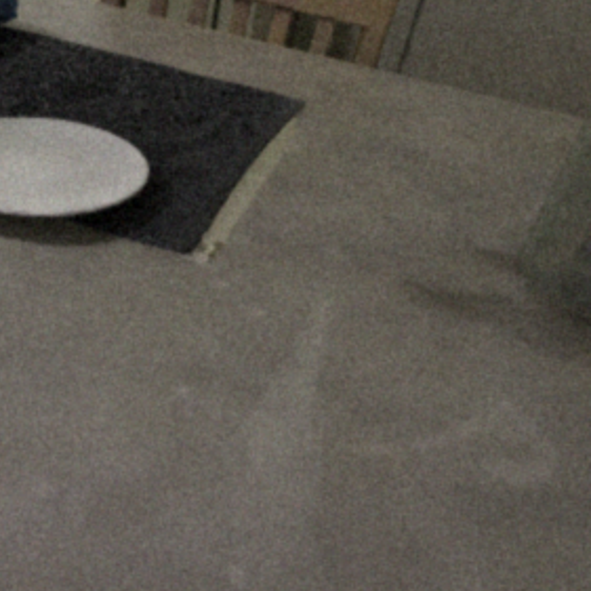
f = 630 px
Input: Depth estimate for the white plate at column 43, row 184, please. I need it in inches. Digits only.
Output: 14.2
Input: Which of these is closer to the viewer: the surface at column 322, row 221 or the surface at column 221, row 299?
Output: surface at column 221, row 299
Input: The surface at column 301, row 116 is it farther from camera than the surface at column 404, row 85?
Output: no
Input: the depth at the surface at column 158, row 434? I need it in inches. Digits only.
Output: 9.5
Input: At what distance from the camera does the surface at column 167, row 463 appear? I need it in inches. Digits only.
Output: 9.1
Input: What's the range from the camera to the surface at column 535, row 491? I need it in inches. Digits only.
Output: 10.7
